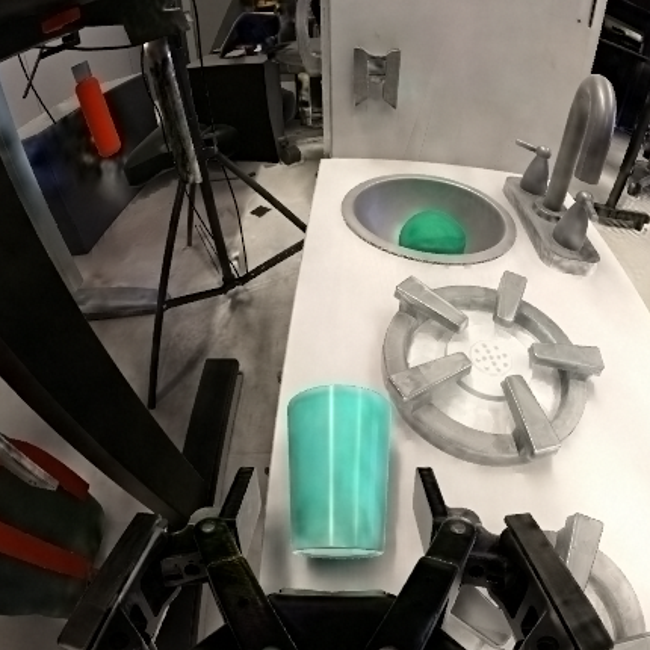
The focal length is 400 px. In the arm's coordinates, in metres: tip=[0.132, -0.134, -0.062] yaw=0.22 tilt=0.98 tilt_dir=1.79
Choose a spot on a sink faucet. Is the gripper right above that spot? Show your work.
Sink faucet: at (591, 132)
Where the gripper would land: (335, 493)
Gap right in the image ≈ 0.168 m
Gap up in the image ≈ 0.184 m
Image right, in the arm's axes = (cos(yaw), sin(yaw)) = (cos(0.22), sin(0.22)) = (0.976, 0.218)
Image up, in the arm's axes = (-sin(yaw), cos(yaw)) = (-0.218, 0.976)
Move = gap right * image right + gap up * image up = 0.168 * (0.976, 0.218) + 0.184 * (-0.218, 0.976) = (0.124, 0.216) m
Target = tip + move = (0.132, -0.134) + (0.124, 0.216) = (0.256, 0.082) m
Distance to move = sqrt(0.124^2 + 0.216^2) = 0.249 m
Lined up (within 0.02 m)? 0.249 >= 0.02, so no
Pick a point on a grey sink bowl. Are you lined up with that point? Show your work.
Grey sink bowl: at (485, 224)
Where the gripper would land: (335, 493)
Gap right in the image ≈ 0.147 m
Gap up in the image ≈ 0.283 m
Image right, in the arm's axes = (cos(yaw), sin(yaw)) = (cos(0.22), sin(0.22)) = (0.976, 0.218)
Image up, in the arm's axes = (-sin(yaw), cos(yaw)) = (-0.218, 0.976)
Move = gap right * image right + gap up * image up = 0.147 * (0.976, 0.218) + 0.283 * (-0.218, 0.976) = (0.082, 0.308) m
Target = tip + move = (0.132, -0.134) + (0.082, 0.308) = (0.214, 0.174) m
Distance to move = sqrt(0.082^2 + 0.308^2) = 0.319 m
Lined up (within 0.02 m)? 0.319 >= 0.02, so no
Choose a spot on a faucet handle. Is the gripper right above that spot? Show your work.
Faucet handle: at (569, 232)
Where the gripper would land: (335, 493)
Gap right in the image ≈ 0.192 m
Gap up in the image ≈ 0.205 m
Image right, in the arm's axes = (cos(yaw), sin(yaw)) = (cos(0.22), sin(0.22)) = (0.976, 0.218)
Image up, in the arm's axes = (-sin(yaw), cos(yaw)) = (-0.218, 0.976)
Move = gap right * image right + gap up * image up = 0.192 * (0.976, 0.218) + 0.205 * (-0.218, 0.976) = (0.143, 0.242) m
Target = tip + move = (0.132, -0.134) + (0.143, 0.242) = (0.275, 0.108) m
Distance to move = sqrt(0.143^2 + 0.242^2) = 0.281 m
Lined up (within 0.02 m)? 0.281 >= 0.02, so no
